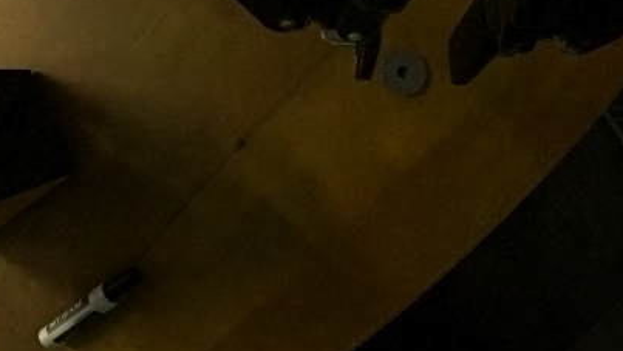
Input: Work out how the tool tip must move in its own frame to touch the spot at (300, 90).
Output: Left by 0.050 m, up by 0.010 m, forward by 0.059 m.
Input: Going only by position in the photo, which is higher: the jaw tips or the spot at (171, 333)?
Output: The jaw tips.
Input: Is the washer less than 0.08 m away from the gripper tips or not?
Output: Yes.
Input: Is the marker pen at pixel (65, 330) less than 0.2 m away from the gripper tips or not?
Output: No.
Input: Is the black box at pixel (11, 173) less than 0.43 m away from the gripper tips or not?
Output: Yes.
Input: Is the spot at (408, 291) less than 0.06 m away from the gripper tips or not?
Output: No.
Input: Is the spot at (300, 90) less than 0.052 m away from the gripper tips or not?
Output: No.
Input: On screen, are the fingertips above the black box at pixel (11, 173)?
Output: Yes.
